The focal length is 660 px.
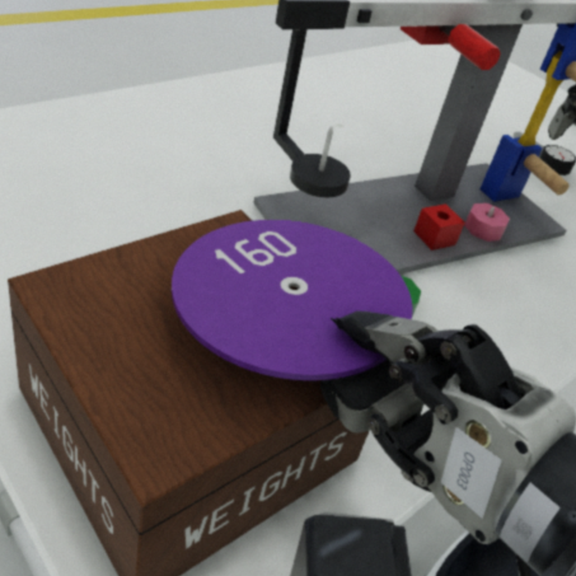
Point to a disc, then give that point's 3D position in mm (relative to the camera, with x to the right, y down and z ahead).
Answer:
(209, 285), at (-44, -3, 374)

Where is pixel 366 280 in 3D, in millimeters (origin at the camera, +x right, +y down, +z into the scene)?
(48, -6, 398)

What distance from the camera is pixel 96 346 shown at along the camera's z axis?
0.37 m

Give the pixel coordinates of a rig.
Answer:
[394,219]

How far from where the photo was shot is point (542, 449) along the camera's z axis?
274 millimetres

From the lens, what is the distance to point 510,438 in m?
0.28

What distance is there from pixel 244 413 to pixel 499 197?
498 mm

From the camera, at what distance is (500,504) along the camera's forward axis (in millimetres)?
293

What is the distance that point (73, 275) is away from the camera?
410 mm

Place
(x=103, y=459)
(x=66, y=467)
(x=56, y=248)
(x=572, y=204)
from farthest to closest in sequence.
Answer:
1. (x=572, y=204)
2. (x=56, y=248)
3. (x=66, y=467)
4. (x=103, y=459)

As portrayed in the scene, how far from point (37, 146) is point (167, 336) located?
0.40 meters

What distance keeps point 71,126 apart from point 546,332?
54.1 cm

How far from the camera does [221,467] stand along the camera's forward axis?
0.34 metres

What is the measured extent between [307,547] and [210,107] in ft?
2.17

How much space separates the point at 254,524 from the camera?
0.42 m

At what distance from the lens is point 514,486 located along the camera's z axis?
10.99 inches

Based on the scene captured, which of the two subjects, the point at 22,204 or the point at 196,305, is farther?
the point at 22,204

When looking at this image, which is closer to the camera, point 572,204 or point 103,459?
point 103,459

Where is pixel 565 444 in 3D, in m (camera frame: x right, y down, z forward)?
(0.117, 0.064, 0.281)
